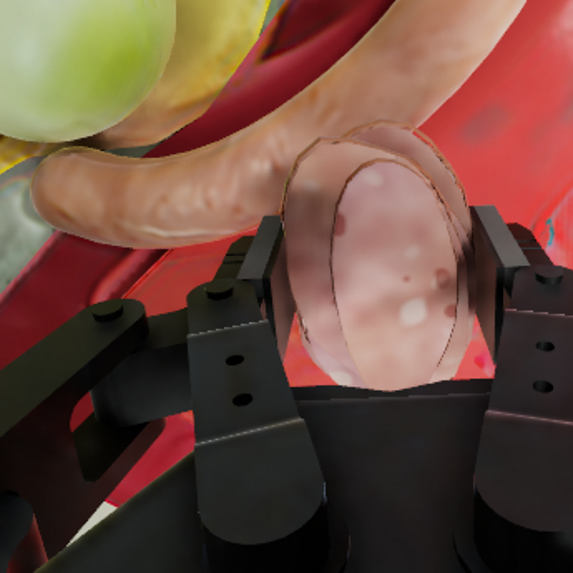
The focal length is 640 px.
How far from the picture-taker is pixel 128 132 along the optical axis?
232 millimetres

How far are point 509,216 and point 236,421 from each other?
0.169 metres

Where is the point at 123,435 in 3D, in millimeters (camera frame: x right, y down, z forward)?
(-27, 25, 118)

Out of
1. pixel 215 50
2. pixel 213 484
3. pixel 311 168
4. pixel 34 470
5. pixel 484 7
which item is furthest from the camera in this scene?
pixel 215 50

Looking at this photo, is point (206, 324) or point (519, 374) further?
point (206, 324)

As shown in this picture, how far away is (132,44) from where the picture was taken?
17.0 centimetres

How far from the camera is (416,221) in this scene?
13.0 centimetres

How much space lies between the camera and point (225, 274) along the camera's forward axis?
5.39 inches

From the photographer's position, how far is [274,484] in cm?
6.6

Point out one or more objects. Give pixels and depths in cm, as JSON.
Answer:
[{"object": "sausage slices", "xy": [382, 239], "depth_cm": 13.3}, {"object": "whole pink sausage", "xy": [153, 211], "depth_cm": 20.7}]

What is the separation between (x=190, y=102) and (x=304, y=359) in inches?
4.22

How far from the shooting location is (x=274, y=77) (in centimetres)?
21.6

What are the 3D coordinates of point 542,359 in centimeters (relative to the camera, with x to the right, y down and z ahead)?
(3.3, 0.9, 8.2)

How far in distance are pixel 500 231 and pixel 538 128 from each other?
0.090 meters

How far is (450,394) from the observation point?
0.289ft

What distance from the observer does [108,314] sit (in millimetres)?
113

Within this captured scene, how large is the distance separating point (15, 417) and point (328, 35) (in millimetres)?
160

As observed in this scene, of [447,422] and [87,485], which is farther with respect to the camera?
[87,485]
